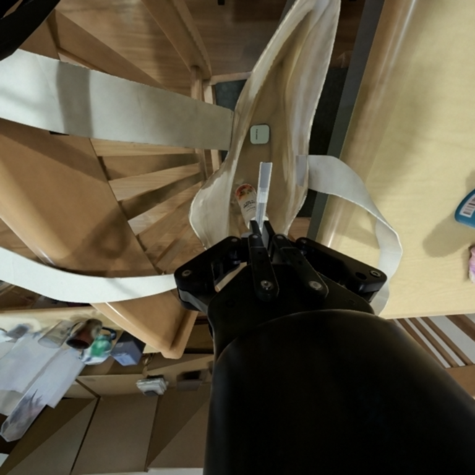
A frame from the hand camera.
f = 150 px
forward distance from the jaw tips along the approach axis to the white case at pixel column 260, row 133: 351 millimetres
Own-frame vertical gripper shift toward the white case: up
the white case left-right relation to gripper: right
